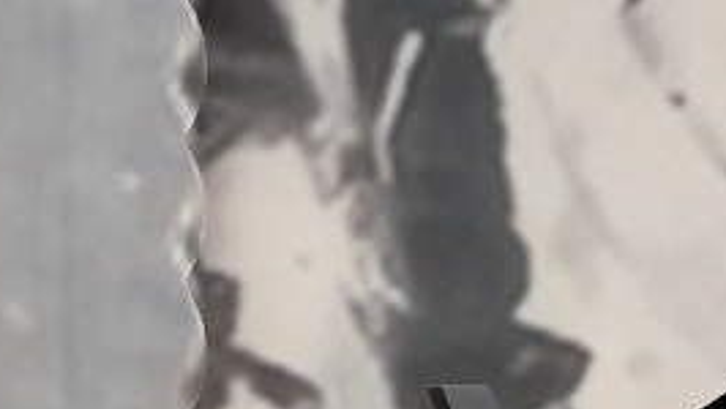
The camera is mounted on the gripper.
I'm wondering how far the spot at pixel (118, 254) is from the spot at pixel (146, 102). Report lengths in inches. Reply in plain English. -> The actual distance between the spot at pixel (146, 102) and the spot at pixel (118, 254) is close to 1.0 inches.
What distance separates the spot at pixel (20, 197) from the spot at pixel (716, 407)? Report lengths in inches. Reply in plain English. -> The distance of the spot at pixel (20, 197) from the spot at pixel (716, 407) is about 9.4 inches.
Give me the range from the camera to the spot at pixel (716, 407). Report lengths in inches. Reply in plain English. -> The depth of the spot at pixel (716, 407) is 0.7 inches.
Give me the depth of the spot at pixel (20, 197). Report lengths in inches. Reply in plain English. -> From the viewpoint of this photo, the spot at pixel (20, 197) is 9.8 inches away.
